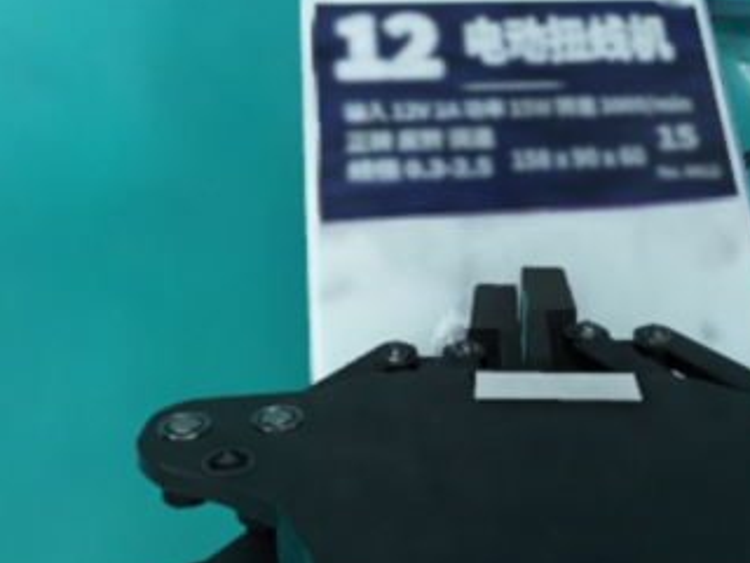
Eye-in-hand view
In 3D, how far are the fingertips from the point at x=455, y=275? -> Distance is 17 millimetres.
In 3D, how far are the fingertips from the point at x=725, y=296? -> Distance is 44 millimetres.
